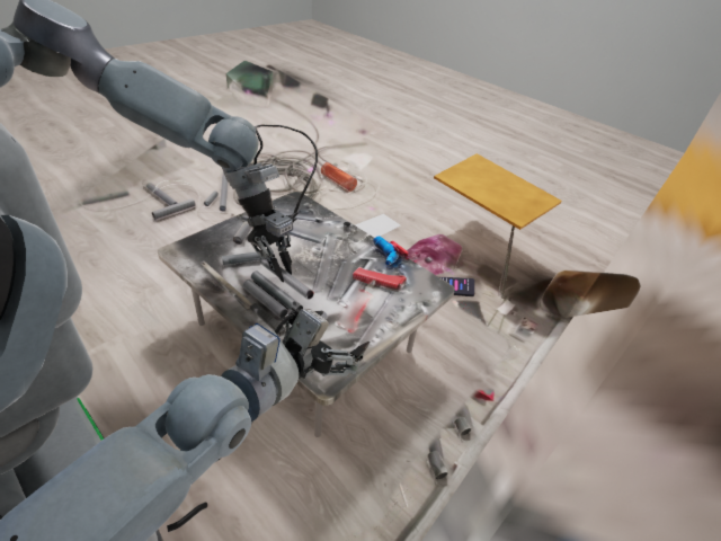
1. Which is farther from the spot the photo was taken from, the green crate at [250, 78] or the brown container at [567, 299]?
Between the green crate at [250, 78] and the brown container at [567, 299], the one lying at greater depth is the green crate.
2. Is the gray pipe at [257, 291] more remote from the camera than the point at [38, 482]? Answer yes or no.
Yes.
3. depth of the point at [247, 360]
In camera coordinates, the point at [247, 360] has a depth of 57.7 cm.
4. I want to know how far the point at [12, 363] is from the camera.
The point at [12, 363] lies at roughly 31.9 cm from the camera.
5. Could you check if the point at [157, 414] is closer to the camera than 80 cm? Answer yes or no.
Yes.
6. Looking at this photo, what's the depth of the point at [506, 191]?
Looking through the camera, the point at [506, 191] is about 145.0 cm away.
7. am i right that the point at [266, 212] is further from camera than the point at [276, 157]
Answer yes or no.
No.
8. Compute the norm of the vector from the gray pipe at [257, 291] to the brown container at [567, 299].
The real-world distance between the gray pipe at [257, 291] and the brown container at [567, 299] is approximately 90.8 cm.
